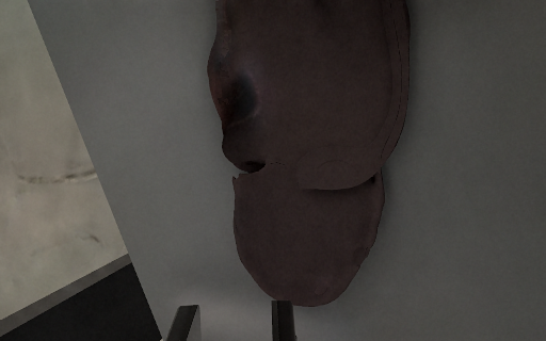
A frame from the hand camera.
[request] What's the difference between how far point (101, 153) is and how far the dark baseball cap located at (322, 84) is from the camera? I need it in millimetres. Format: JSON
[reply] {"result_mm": 90}
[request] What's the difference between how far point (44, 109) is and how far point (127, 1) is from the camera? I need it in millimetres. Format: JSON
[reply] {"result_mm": 942}
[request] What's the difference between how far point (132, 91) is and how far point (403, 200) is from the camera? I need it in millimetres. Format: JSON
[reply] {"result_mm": 53}
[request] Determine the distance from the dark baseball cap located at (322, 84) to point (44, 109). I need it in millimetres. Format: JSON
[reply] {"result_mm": 1224}
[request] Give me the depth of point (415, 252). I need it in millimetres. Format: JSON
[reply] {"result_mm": 346}
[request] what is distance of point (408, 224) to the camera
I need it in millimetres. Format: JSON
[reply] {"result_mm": 345}
